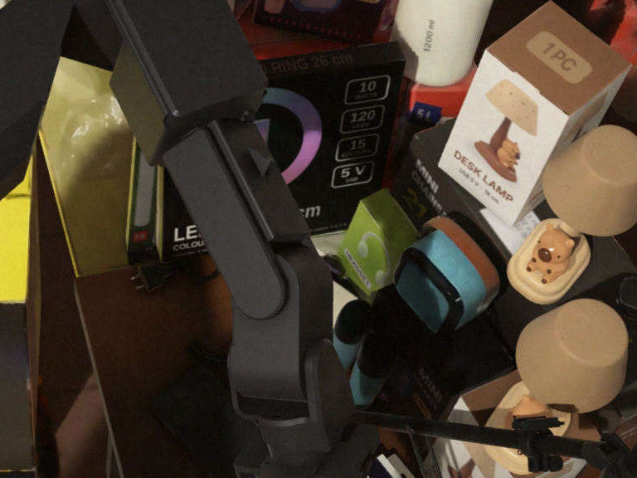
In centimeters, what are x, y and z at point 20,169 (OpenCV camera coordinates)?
(-21.5, -5.0, 93.7)

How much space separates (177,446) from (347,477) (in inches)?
16.79

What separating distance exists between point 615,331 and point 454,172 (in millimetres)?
293

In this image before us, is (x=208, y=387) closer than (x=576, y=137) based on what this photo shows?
No

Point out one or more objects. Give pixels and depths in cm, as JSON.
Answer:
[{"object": "microphone", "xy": [385, 358], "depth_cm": 131.5}, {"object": "blue cube speaker", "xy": [440, 298], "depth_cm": 126.0}, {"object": "table lamp box", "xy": [503, 170], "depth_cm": 126.8}]

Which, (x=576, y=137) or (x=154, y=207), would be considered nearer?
(x=576, y=137)

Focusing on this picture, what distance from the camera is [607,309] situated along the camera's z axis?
1109 millimetres

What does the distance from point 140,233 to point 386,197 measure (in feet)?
1.021

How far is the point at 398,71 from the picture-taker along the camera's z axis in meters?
1.355

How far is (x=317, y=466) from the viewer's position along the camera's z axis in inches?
38.87

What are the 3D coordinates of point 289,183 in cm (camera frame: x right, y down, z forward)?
(-3.2, -6.1, 142.6)

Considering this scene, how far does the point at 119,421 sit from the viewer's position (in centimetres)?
136.7

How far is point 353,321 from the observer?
52.59 inches

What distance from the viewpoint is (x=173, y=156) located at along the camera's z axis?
96.9 centimetres

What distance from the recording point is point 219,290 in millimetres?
1472

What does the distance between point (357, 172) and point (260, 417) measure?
52.1cm

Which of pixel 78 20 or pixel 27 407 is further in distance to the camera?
pixel 27 407

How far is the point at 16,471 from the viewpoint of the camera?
2197 mm
